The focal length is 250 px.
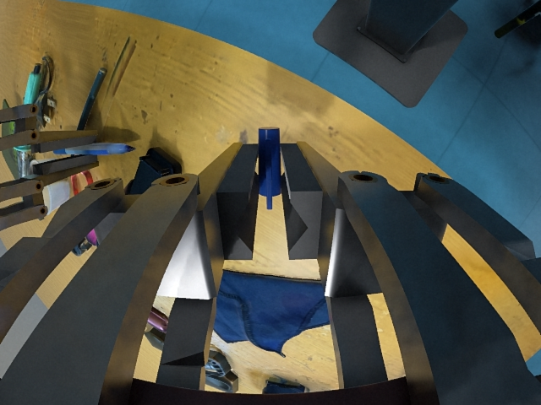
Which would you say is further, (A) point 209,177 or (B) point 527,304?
(A) point 209,177

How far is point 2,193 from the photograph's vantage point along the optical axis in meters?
0.096

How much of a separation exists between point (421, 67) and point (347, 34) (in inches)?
10.49

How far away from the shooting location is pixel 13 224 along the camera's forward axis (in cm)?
10.6

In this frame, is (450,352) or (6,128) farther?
(6,128)

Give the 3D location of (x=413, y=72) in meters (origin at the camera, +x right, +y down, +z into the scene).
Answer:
(0.466, -0.422, 0.655)

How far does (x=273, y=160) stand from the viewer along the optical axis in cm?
10.7

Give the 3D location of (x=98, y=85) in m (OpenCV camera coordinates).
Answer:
(-0.153, -0.104, 0.172)

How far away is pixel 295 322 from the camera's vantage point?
0.193m

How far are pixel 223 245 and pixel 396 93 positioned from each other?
2.770ft

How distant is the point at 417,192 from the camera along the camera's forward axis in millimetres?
48

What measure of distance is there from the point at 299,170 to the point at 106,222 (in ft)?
0.171

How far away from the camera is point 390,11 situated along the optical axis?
425mm

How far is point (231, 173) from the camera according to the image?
0.071 meters

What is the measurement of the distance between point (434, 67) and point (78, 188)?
0.957m

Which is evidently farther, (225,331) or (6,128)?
(6,128)

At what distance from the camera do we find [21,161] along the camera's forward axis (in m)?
0.230
